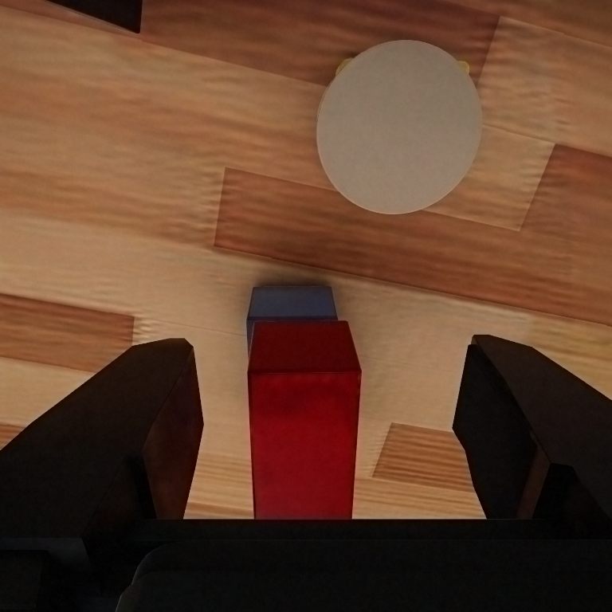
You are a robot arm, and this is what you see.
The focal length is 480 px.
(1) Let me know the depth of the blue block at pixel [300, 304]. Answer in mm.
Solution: 157 mm
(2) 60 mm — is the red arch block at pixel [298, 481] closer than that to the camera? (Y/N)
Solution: N
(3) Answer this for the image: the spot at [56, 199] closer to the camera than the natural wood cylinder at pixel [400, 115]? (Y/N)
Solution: N
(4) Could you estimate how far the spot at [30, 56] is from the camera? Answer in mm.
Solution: 141 mm
